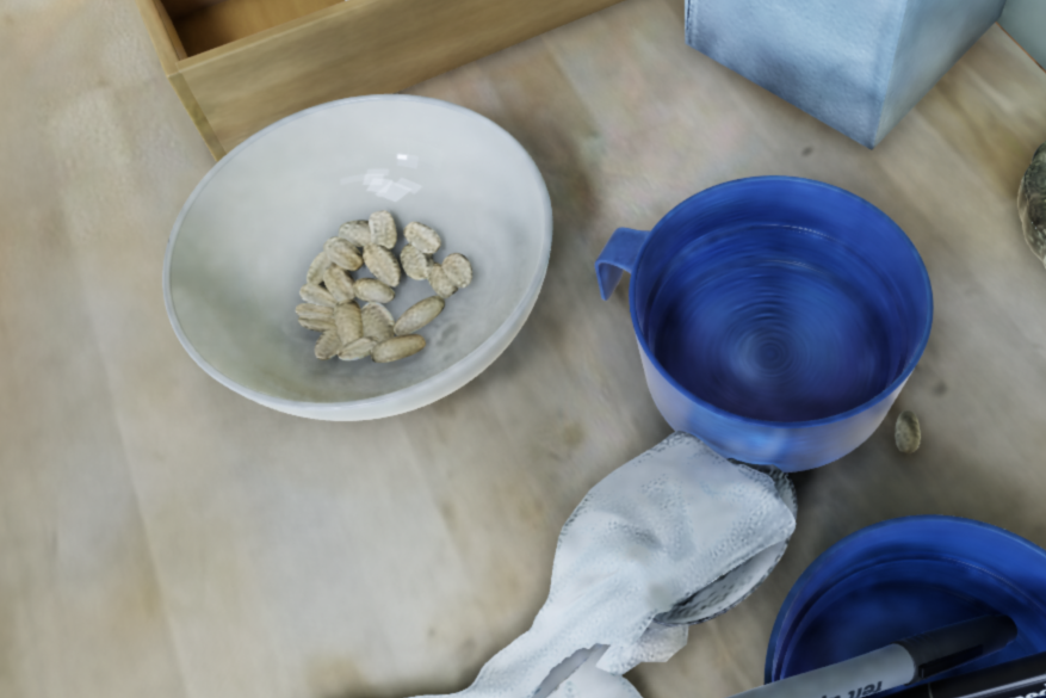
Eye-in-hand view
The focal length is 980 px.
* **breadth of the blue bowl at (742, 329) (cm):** 11
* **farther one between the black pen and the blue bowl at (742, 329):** blue bowl
